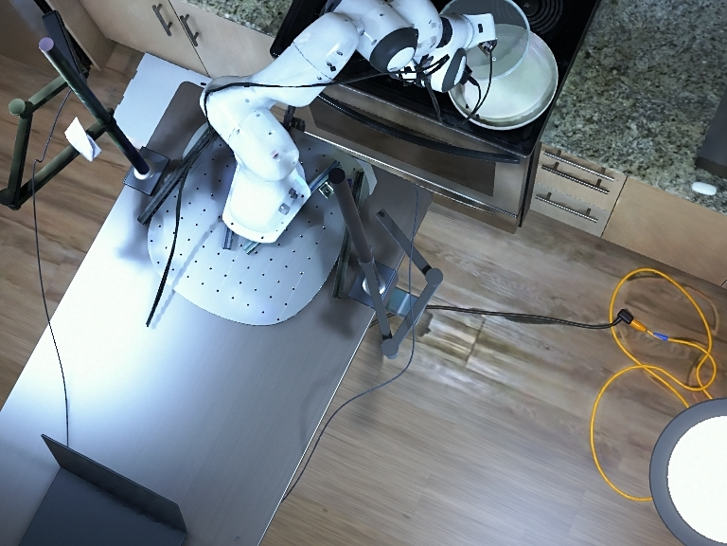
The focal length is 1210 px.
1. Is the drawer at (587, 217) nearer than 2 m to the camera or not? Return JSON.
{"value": false}
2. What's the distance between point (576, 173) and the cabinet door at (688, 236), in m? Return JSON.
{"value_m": 0.39}
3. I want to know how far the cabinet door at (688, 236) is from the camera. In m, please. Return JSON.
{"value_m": 3.50}
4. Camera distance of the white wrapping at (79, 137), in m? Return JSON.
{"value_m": 2.53}
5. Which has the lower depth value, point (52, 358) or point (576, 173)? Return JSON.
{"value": "point (52, 358)"}
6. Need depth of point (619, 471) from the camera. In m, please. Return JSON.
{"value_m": 3.83}
